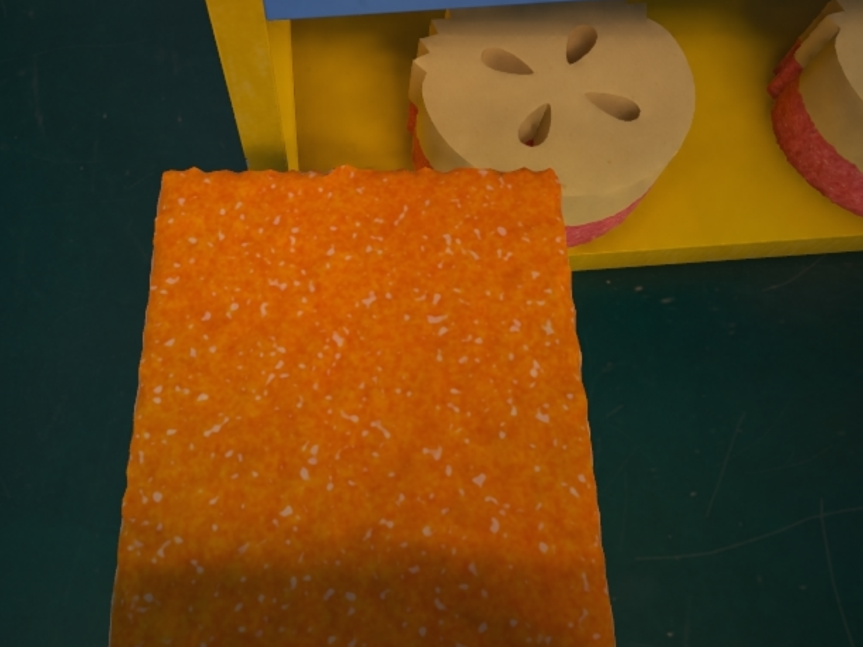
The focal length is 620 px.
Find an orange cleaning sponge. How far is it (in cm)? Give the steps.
Pixel: (280, 462)
Endpoints: (128, 463), (593, 463)
Size in the image = 593 - 128 = 465 px
Real size ≈ 6.7 cm
Depth = focal length · real size / size in the image = 620 · 6.7 / 465 = 8.9 cm
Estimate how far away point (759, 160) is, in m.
0.26
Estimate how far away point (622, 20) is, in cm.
23.2
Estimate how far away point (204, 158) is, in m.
0.27
